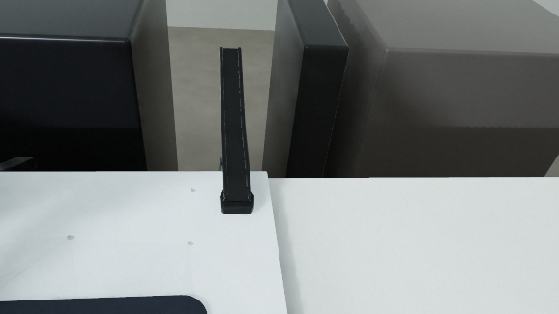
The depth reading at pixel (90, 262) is 24.1 cm.
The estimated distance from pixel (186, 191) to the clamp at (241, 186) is 4.0 cm.
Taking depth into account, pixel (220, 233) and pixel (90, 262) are 7.6 cm apart.
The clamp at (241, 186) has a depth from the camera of 28.2 cm.
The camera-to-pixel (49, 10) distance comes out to 57.1 cm.
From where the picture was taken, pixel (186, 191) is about 29.2 cm away.
